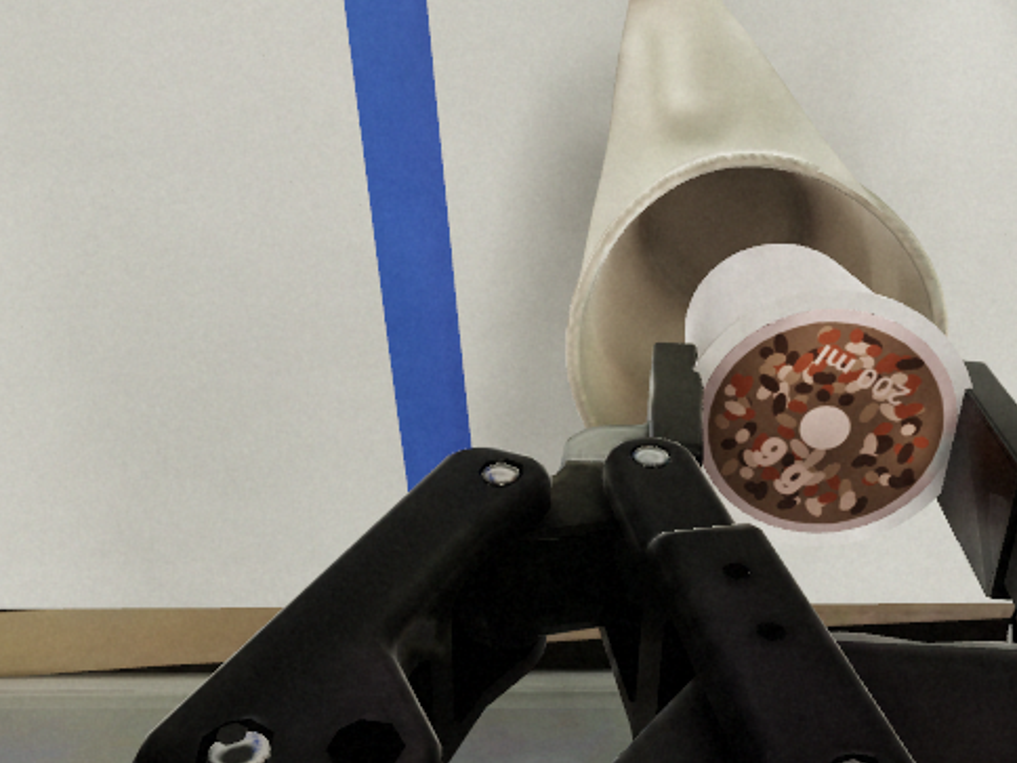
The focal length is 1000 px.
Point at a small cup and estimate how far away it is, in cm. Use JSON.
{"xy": [803, 347], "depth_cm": 15.2}
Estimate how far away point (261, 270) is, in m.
0.317
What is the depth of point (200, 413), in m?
0.338
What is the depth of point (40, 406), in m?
0.339
